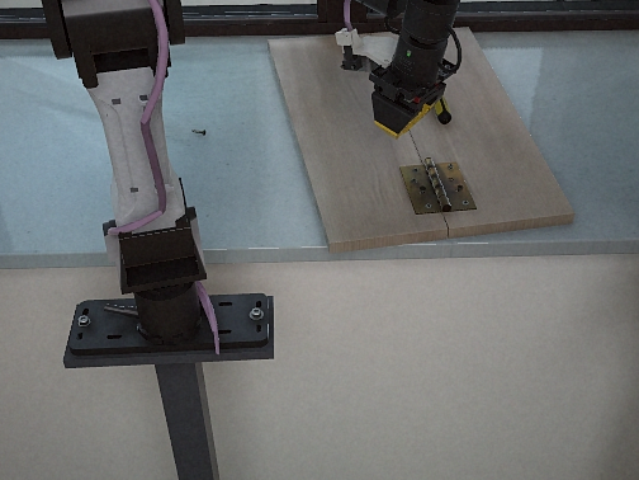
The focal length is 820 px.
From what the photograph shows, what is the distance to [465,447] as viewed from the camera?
49.80 inches

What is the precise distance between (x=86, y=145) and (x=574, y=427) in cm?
82.7

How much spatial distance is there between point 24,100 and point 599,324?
0.89m

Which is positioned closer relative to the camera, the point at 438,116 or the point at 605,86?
the point at 438,116

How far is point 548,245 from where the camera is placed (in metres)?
0.98

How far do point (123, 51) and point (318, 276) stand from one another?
487 mm

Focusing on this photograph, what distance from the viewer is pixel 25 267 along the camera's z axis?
984mm

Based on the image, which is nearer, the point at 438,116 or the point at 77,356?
the point at 77,356

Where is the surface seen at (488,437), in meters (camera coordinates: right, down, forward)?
(0.258, 0.301, 1.250)

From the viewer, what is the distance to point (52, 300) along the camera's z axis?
1054 mm

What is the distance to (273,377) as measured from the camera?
1.16m

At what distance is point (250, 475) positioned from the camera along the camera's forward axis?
1.30 m

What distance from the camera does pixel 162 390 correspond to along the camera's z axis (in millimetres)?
888

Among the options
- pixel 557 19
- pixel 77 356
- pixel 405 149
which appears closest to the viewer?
pixel 77 356

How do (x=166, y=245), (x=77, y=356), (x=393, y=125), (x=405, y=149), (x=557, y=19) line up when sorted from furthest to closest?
1. (x=557, y=19)
2. (x=405, y=149)
3. (x=393, y=125)
4. (x=77, y=356)
5. (x=166, y=245)

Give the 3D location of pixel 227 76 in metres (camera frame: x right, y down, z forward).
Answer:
(-0.144, -0.255, 1.291)

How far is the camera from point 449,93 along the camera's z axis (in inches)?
47.73

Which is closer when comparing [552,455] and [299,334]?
[299,334]

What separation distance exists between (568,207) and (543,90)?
12.39 inches

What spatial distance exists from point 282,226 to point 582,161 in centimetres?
42.2

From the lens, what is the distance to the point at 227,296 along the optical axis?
2.872 feet

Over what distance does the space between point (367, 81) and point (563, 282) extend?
42.4cm

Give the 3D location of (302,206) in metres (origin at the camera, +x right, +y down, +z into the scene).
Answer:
(-0.021, -0.042, 1.034)
